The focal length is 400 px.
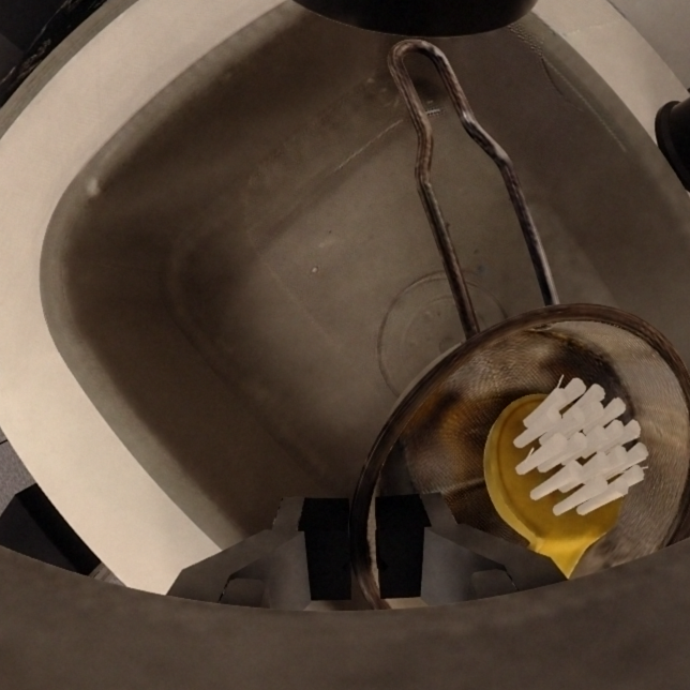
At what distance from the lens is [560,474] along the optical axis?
0.227 ft

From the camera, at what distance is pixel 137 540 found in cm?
10.3

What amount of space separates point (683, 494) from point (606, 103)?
118 mm

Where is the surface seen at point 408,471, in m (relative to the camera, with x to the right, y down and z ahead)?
(0.017, 0.035, 0.104)

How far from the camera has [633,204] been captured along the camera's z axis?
105mm

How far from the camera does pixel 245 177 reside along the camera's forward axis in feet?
0.50

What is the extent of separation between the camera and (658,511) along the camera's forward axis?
0.08 meters

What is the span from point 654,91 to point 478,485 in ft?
0.50

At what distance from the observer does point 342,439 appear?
0.17 metres

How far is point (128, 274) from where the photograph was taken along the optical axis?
129mm

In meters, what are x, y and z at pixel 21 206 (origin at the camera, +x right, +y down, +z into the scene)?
(-0.109, -0.044, 0.096)

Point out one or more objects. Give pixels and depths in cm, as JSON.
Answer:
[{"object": "yellow brush", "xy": [534, 446], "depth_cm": 8.6}]

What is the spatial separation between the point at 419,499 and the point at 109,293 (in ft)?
0.37

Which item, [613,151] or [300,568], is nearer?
[300,568]

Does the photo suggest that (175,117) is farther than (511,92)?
No

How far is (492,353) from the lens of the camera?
100 millimetres

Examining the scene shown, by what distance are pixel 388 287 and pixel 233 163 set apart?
0.263 feet
